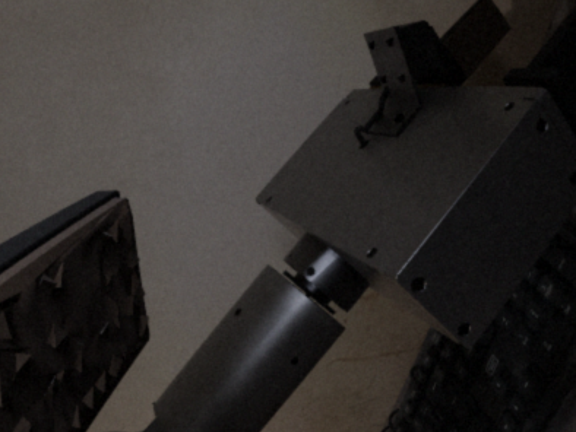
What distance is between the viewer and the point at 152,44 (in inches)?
13.31

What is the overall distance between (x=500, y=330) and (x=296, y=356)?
0.182 meters

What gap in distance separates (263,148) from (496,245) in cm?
26.0

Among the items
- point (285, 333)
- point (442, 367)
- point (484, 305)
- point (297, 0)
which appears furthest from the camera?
point (442, 367)

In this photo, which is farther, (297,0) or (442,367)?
(442,367)

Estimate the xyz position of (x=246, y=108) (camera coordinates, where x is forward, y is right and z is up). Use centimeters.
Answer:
(38.4, -3.0, 7.6)

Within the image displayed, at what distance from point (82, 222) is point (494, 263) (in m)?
0.138

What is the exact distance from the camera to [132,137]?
371mm

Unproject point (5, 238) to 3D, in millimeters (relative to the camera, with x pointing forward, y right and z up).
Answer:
(382, -217, -14)

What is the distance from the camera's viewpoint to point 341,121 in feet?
0.907

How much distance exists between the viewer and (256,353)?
0.208 m

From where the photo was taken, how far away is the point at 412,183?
0.185 meters

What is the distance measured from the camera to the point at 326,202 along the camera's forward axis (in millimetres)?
225

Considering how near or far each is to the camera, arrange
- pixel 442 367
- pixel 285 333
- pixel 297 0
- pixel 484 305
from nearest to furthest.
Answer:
pixel 484 305
pixel 285 333
pixel 297 0
pixel 442 367

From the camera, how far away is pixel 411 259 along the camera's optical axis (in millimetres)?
158

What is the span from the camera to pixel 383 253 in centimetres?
17.0

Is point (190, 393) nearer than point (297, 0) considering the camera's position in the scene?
Yes

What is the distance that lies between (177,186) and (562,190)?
29.0 cm

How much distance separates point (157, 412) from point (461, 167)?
0.508 ft

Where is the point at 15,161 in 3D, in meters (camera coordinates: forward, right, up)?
(0.352, -0.192, 0.040)

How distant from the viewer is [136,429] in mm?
550

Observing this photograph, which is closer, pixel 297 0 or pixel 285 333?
pixel 285 333

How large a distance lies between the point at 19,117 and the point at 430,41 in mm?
269
